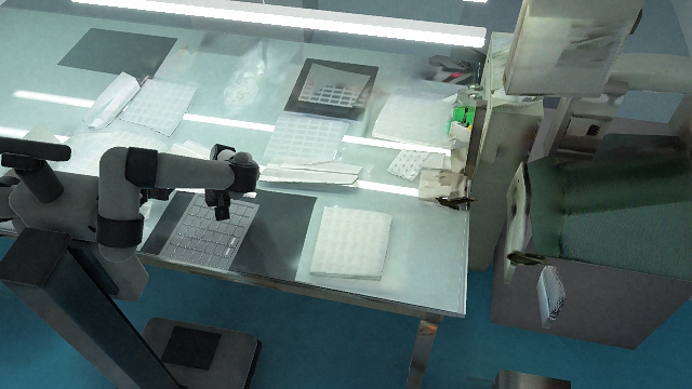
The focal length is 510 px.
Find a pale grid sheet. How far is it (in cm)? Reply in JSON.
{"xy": [313, 146], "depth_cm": 189.6}
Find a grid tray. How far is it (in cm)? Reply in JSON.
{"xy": [195, 246], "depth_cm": 162.3}
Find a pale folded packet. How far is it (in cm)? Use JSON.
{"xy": [119, 99], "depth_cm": 207.3}
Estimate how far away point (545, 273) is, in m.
1.621
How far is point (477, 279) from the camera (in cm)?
239.8
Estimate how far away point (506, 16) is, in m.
2.432
